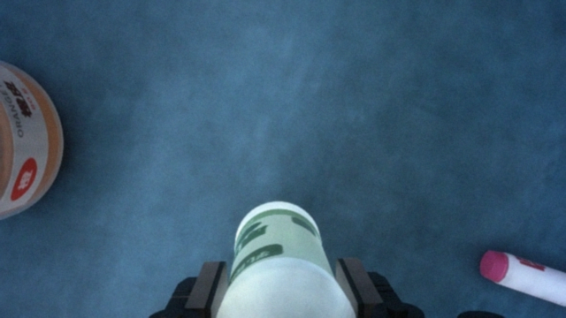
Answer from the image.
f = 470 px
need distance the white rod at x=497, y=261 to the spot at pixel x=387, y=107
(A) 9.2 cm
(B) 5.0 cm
(A)
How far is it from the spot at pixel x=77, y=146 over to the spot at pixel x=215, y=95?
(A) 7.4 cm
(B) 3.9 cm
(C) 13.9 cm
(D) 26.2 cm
(A)
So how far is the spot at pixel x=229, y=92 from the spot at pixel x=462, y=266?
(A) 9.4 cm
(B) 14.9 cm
(B)
